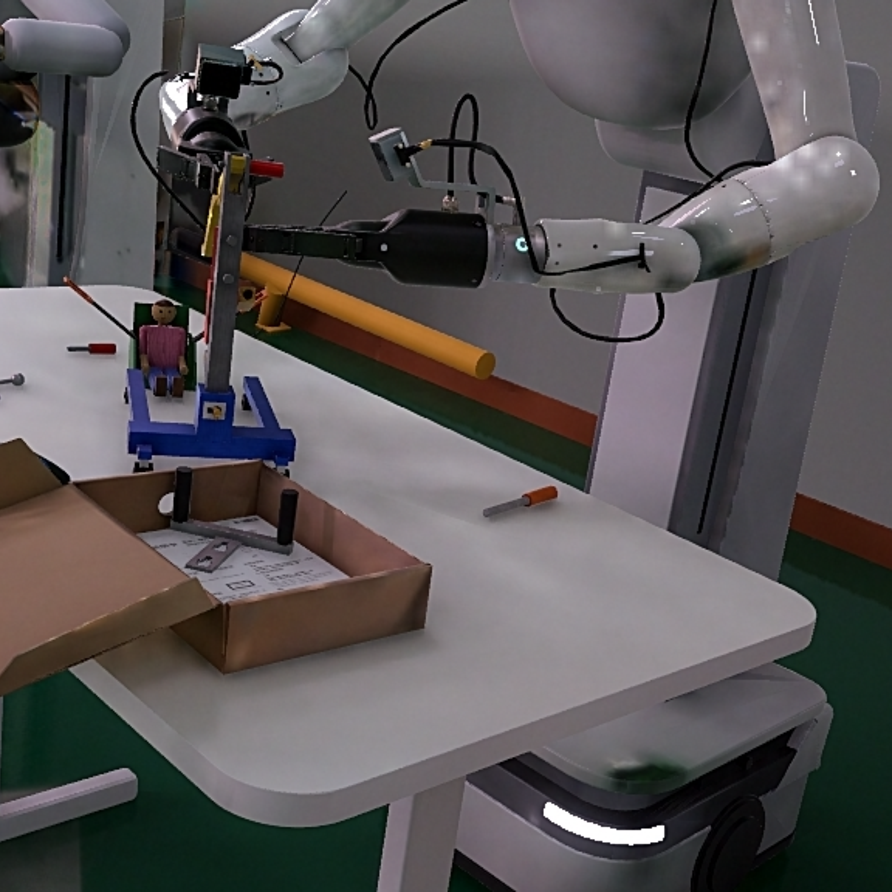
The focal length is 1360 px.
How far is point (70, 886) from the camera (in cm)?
183.7
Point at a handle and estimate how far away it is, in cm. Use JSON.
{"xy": [285, 530], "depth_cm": 109.6}
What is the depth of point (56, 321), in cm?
171.8
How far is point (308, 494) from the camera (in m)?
1.122
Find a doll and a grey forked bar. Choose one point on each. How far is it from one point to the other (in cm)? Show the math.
Doll: at (163, 344), depth ≈ 152.4 cm
Grey forked bar: at (228, 236), depth ≈ 119.4 cm
Gap across the image ≈ 14.6 cm
Depth gap = 152.4 − 119.4 = 33.0 cm
Distance = √(gap across the image² + depth gap²) = √(14.6² + 33.0²) = 36.1 cm
